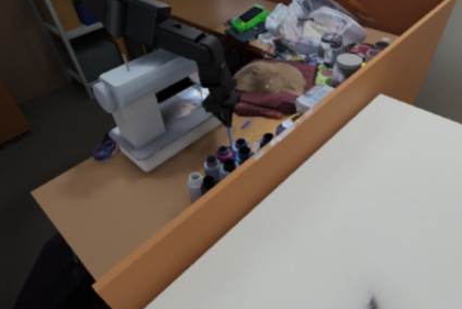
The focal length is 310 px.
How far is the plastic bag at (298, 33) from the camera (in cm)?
135.8
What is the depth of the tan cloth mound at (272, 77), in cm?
121.8
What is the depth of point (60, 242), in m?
1.184
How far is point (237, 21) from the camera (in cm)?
154.3
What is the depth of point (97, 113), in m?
2.419
